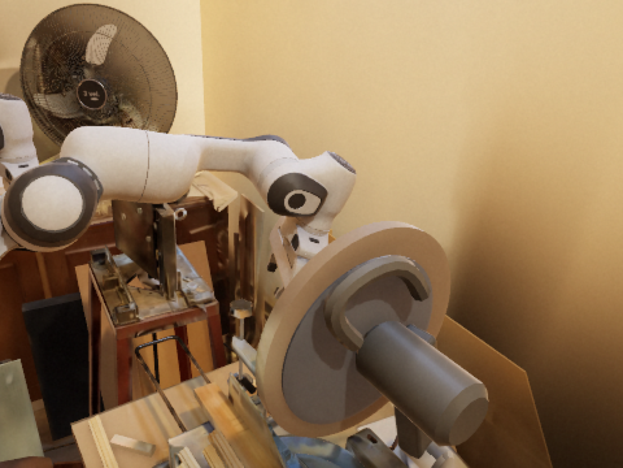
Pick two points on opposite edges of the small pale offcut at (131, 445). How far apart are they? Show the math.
Actual span ~ 9.2 cm
Edge pixels: (111, 440), (154, 451)
Apparent span = sqrt((154 - 111)**2 + (451 - 440)**2) = 44 px
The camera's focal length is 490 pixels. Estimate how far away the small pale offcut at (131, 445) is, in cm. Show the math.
Distance = focal length * actual span / apparent span = 490 * 9.2 / 44 = 102.5 cm
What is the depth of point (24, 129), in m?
1.088
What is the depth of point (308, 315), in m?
0.599
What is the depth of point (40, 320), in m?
1.863
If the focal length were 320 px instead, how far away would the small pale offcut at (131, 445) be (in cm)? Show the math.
Distance = focal length * actual span / apparent span = 320 * 9.2 / 44 = 66.9 cm
